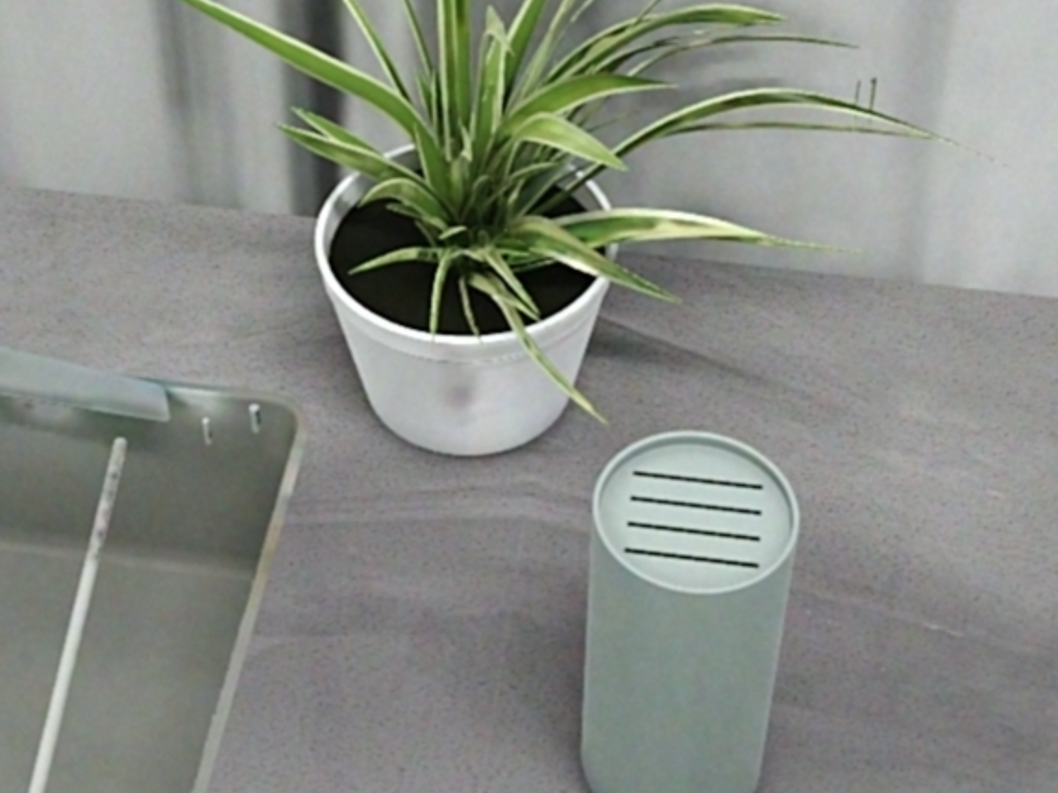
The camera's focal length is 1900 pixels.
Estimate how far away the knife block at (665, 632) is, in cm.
95.0
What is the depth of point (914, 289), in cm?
133.6
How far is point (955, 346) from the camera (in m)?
1.293
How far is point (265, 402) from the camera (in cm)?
127.6
